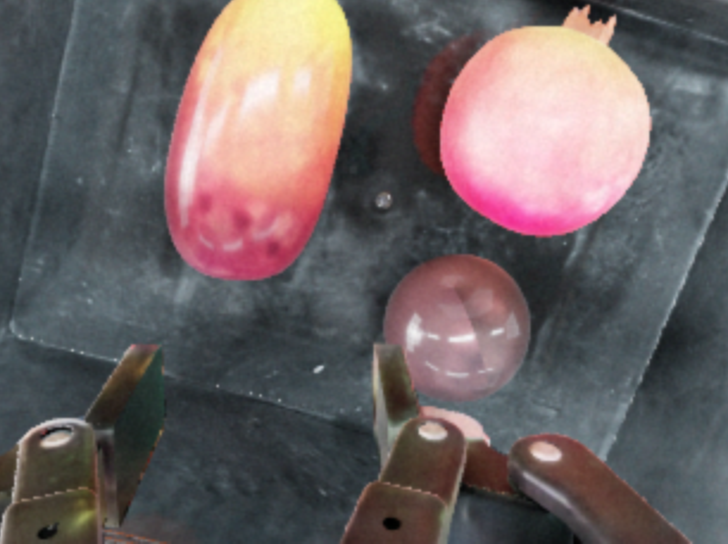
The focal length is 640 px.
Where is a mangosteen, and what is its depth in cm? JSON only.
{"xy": [467, 329], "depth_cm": 25.0}
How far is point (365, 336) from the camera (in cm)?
31.1
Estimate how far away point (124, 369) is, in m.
0.14
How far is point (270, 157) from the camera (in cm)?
23.2
